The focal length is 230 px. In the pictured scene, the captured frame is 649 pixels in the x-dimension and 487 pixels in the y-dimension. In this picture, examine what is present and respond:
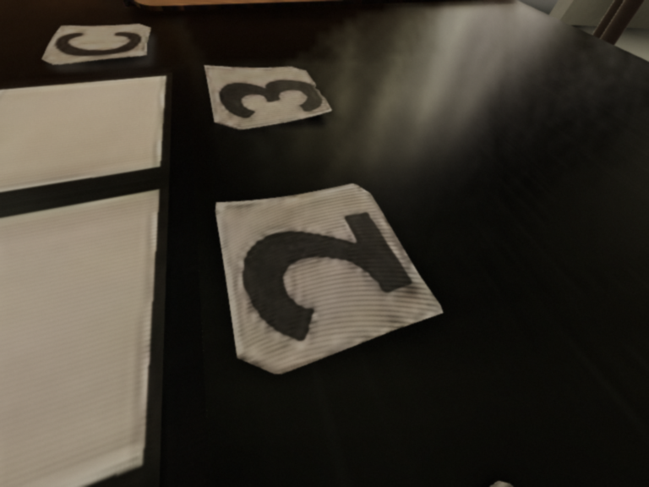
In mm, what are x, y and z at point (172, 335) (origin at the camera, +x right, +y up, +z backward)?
(-44, -26, -66)

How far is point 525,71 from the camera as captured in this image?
0.549 ft

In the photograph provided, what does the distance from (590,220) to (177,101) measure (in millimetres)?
208

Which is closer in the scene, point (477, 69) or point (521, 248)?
point (521, 248)

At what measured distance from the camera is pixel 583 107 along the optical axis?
0.473ft

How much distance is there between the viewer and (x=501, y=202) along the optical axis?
0.326 ft

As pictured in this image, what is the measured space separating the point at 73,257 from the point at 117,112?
0.087m

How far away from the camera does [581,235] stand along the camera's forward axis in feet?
0.302

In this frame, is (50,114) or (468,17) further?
(468,17)

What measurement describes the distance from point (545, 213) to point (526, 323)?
54 mm

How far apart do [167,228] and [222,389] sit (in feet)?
0.192

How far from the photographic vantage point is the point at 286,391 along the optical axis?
6.1 centimetres

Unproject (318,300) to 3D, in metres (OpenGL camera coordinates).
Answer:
(-0.002, -0.018, -0.072)

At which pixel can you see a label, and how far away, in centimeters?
(326, 255), 8.1 centimeters

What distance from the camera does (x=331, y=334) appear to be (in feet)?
0.220

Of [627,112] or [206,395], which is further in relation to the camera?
[627,112]

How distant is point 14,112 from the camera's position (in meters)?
0.115

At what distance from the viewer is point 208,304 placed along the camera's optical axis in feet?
0.235
